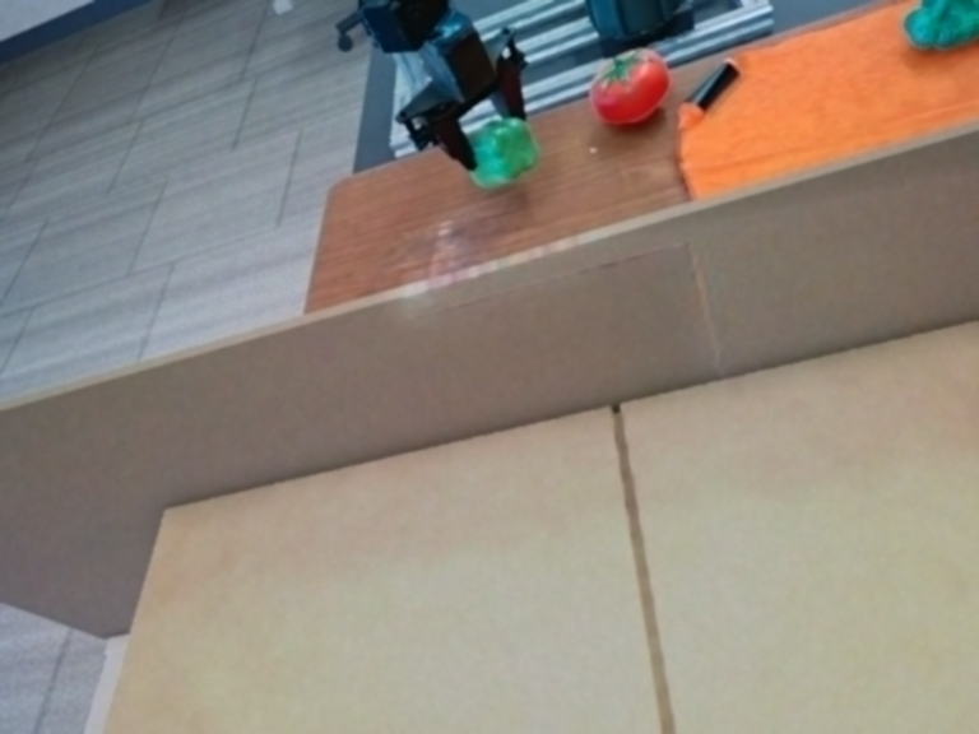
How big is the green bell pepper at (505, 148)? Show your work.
Actual span ≈ 4.3 cm
Opposite edges: (475, 159), (532, 139)
Span in pixels = sqrt((532 - 475)^2 + (159 - 139)^2) = 60 px
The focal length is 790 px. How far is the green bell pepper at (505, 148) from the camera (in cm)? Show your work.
Distance = focal length * actual span / span in pixels = 790 * 4.3 / 60 = 56.6 cm
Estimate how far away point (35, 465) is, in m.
0.386
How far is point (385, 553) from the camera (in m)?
0.361
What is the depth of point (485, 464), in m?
0.373
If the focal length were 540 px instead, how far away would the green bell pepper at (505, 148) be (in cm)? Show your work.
Distance = focal length * actual span / span in pixels = 540 * 4.3 / 60 = 38.7 cm
